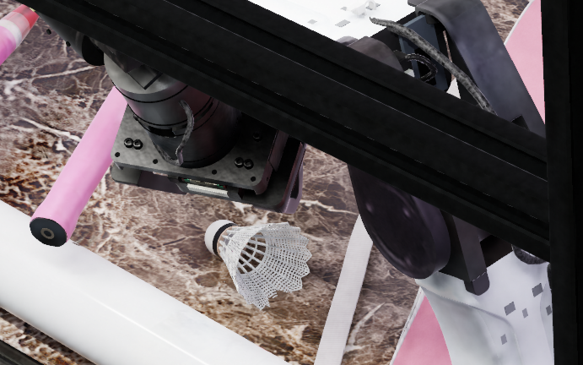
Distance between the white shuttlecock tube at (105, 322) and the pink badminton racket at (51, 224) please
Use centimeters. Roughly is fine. 8 cm.
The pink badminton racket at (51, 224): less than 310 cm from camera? Yes.
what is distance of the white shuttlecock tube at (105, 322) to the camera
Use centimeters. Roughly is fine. 205 cm.
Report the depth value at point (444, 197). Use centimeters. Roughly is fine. 115 cm.
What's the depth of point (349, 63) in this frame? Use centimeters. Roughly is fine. 118 cm.
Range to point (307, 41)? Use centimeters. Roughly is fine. 119 cm.
